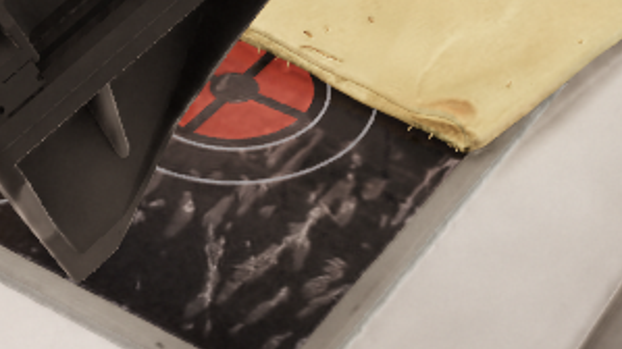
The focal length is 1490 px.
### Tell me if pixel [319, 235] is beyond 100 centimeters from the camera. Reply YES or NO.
NO

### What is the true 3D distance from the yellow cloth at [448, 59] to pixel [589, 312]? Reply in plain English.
About 10.3 centimeters apart.

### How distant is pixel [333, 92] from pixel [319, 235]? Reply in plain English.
That's roughly 6.6 centimeters.

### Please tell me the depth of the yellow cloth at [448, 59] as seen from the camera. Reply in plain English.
It's about 47.1 centimeters away.

